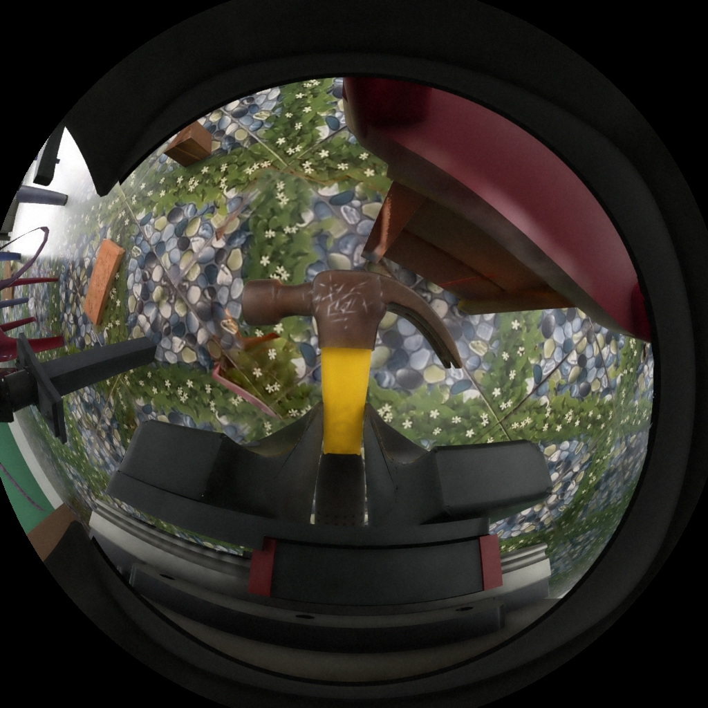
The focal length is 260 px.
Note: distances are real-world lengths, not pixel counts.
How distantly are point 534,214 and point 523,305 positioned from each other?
0.219 m

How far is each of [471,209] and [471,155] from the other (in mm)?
30

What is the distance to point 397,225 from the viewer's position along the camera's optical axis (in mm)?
260

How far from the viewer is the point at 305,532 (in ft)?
0.081

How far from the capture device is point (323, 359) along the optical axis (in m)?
0.141

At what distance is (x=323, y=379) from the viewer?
14.1 cm

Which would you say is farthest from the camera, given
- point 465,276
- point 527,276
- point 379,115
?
point 465,276

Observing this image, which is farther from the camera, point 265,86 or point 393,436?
point 393,436

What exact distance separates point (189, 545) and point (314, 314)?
0.125 meters

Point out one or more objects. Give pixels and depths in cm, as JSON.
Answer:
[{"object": "wooden block", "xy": [200, 142], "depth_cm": 38.8}, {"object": "small orange-brown block", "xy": [111, 254], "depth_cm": 47.7}]

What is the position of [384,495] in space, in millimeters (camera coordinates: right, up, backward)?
(9, -42, -68)

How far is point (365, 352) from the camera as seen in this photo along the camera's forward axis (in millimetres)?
142

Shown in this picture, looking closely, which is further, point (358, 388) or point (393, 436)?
point (358, 388)

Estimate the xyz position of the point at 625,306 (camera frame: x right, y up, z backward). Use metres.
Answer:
(0.184, 0.032, -0.103)

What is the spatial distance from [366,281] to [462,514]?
5.01 inches

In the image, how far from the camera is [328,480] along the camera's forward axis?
0.133 m

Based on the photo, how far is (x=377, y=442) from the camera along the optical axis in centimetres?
8.7

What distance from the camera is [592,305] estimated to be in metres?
0.111
